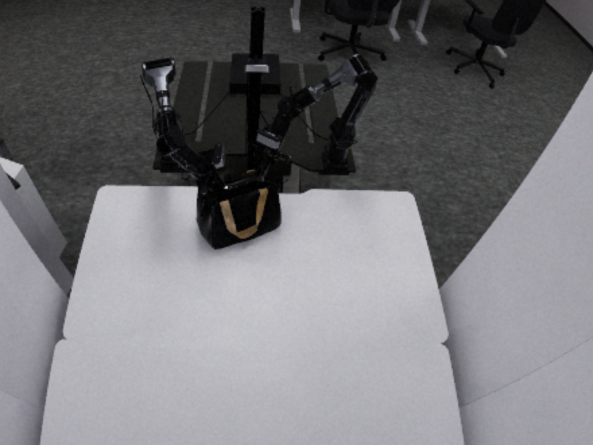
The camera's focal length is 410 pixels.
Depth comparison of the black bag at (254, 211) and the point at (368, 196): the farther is the point at (368, 196).
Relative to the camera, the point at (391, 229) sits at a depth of 1.41 meters.
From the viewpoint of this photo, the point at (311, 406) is 1.04 meters away.
